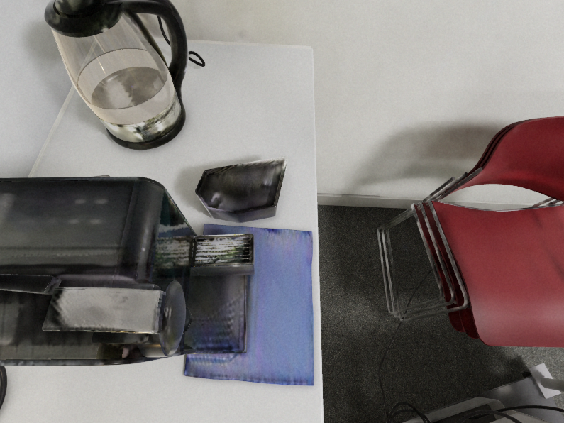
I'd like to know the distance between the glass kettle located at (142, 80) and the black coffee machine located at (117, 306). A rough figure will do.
42 cm

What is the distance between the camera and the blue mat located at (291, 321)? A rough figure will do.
45 cm

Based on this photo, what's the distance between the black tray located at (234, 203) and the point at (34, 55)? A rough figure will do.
51 cm

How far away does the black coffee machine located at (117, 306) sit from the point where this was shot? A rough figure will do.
21 cm

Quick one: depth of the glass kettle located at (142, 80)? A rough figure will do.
47 cm

